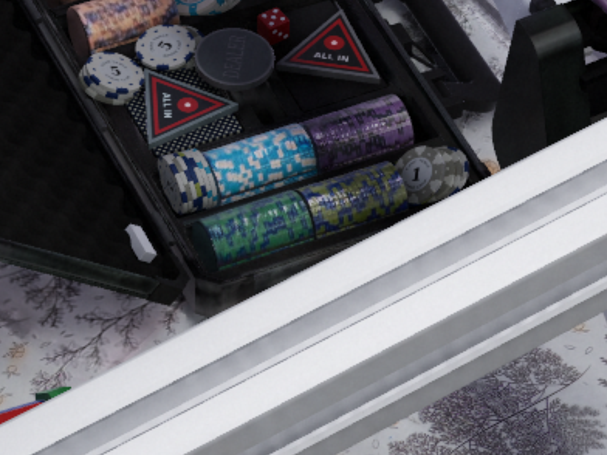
> Determine whether the red die located at (267, 23) is positioned at a distance of less than 5 metres from the camera.
A: No B: Yes
B
> Quick one: the spot at (510, 218) nearer the lens than the dealer button located at (243, 58)?
A: No B: Yes
B
> Tell me: the spot at (53, 102) or the spot at (2, 452), which is nearer the camera?
A: the spot at (2, 452) B: the spot at (53, 102)
A
> Could you tell me how far apart the spot at (191, 201) and the dealer button located at (243, 58) really are?
A: 0.24 metres B: 0.13 metres
B
> Camera distance of the spot at (264, 44)?
A: 22.64 metres B: 2.55 metres C: 5.28 metres D: 10.94 metres
B
> At what distance from the camera does the spot at (99, 268) appear?
A: 0.59 metres B: 2.35 metres C: 4.68 metres D: 1.18 metres
B
> Could you tell me how far apart the red die located at (267, 23) and the spot at (510, 218) really are?
A: 1.39 metres B: 2.07 metres
A
> distance camera the spot at (112, 167)
A: 5.07 metres B: 2.48 metres
B
